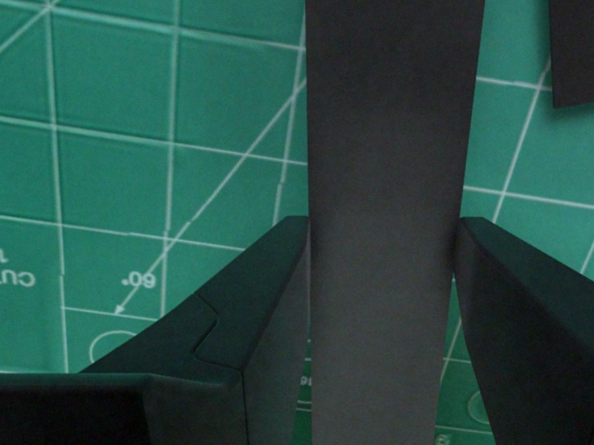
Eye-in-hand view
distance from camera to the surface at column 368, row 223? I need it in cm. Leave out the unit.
10.9

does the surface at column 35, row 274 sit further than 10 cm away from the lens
Yes.

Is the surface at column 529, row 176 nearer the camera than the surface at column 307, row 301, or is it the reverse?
surface at column 307, row 301

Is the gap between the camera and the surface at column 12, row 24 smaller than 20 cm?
Yes.

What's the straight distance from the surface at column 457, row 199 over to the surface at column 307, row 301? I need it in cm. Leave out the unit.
3.0

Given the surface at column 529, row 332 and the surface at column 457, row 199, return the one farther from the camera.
surface at column 457, row 199

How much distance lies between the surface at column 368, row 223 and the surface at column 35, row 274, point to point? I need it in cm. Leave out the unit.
9.7

